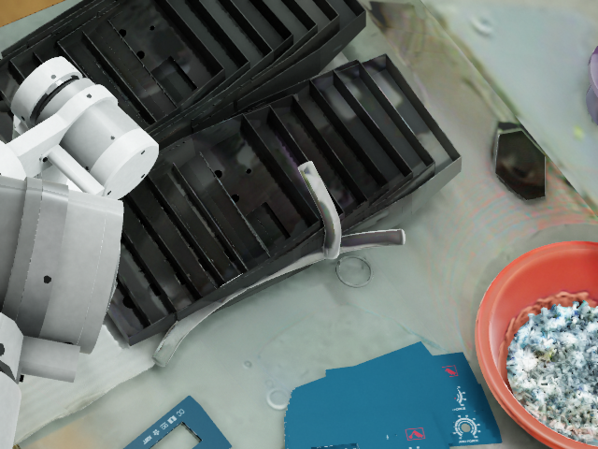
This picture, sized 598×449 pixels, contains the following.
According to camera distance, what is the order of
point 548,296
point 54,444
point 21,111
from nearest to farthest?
1. point 21,111
2. point 54,444
3. point 548,296

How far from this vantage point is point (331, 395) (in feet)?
6.876

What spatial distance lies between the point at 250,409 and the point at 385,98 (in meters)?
0.332

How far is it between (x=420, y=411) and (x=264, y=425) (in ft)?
0.473

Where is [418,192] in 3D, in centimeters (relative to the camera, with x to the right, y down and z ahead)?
(11.1, -3.0, 215.6)

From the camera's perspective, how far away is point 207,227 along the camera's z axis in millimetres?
2150

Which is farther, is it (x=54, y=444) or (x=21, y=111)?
(x=54, y=444)

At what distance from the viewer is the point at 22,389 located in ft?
6.676

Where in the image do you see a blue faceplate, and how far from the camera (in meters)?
(208, 431), 2.051 meters

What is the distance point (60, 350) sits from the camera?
47.47 inches

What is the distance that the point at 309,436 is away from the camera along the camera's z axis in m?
2.066

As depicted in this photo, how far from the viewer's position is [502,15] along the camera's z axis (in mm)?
2381

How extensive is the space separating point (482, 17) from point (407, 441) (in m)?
0.511

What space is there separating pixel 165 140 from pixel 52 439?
31.2 centimetres

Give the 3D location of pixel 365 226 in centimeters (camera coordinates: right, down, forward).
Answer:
(6.2, 0.2, 215.2)

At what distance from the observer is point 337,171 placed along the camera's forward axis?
2.166 metres

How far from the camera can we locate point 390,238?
2.110 meters

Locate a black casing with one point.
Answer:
(221,144)

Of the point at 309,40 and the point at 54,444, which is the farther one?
the point at 309,40

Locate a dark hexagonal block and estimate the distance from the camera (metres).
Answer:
[513,154], 2.268 metres
